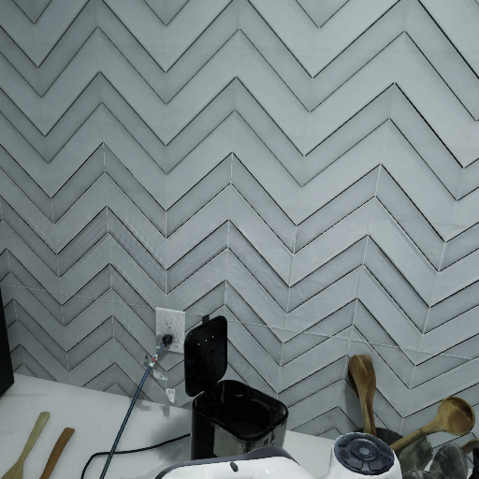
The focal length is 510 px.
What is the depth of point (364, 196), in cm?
103.6
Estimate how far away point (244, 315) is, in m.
1.23
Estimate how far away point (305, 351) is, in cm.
121.7
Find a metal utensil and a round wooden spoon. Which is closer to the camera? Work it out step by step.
Metal utensil: at (442, 467), depth ≈ 89.0 cm
Round wooden spoon: at (451, 408), depth ≈ 99.8 cm
Comparison: 89.0 < 99.8
Closer: metal utensil
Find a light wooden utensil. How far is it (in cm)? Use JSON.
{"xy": [361, 370], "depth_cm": 108.8}
